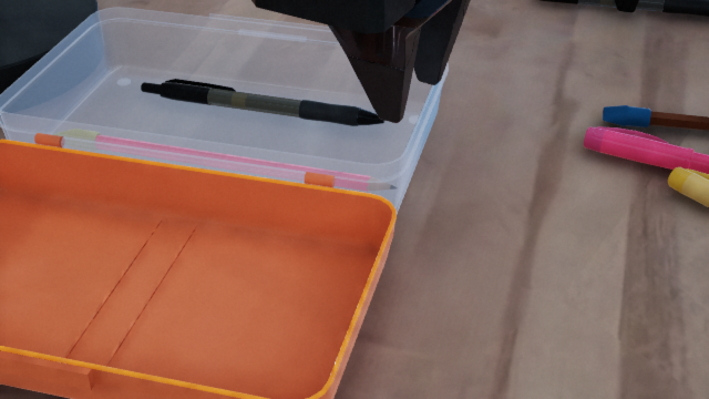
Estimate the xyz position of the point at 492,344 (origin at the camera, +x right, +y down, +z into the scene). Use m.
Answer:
(0.057, 0.059, 0.417)

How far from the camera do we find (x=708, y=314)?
1.414ft

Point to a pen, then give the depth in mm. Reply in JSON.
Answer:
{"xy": [183, 90], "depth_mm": 569}

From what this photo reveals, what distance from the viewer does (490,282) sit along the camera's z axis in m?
0.449

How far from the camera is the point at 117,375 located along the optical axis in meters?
0.366

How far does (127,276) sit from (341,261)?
9.5cm

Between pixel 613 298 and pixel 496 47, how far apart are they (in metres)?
0.240

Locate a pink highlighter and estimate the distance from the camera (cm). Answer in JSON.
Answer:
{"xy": [615, 136], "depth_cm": 52.3}

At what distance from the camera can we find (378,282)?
45.0 centimetres

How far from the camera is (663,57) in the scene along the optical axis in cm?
62.1

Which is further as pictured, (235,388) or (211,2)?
(211,2)

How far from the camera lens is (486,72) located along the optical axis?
607mm

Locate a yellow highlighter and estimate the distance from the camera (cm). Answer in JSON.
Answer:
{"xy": [690, 188], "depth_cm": 49.1}

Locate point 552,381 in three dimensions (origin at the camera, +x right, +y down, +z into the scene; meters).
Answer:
(0.078, 0.072, 0.399)

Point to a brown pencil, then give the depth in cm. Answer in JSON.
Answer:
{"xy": [632, 118], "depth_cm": 54.8}

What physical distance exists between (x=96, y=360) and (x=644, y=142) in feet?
0.953

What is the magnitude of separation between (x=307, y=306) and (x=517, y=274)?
0.316ft

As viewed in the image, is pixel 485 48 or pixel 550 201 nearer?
pixel 550 201

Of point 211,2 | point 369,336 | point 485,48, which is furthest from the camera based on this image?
point 211,2

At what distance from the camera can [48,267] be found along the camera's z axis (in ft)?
1.493

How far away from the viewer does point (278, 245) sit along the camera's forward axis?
0.466 m
